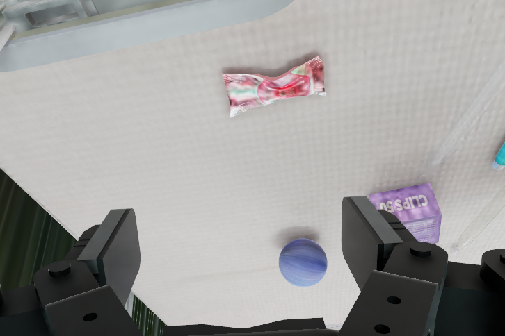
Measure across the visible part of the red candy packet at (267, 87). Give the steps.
True size: about 8.4 cm
Opposite edges: (227, 95), (324, 77)
Size in the image = sqrt((324 - 227)^2 + (95 - 77)^2) = 99 px
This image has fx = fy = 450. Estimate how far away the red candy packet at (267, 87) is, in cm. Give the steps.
Distance = focal length * true size / size in the image = 450 * 8.4 / 99 = 38.2 cm
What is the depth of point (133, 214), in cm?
14.9
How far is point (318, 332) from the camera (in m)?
0.083
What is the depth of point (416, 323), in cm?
7.4
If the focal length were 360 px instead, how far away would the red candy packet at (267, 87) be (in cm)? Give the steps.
Distance = focal length * true size / size in the image = 360 * 8.4 / 99 = 30.5 cm
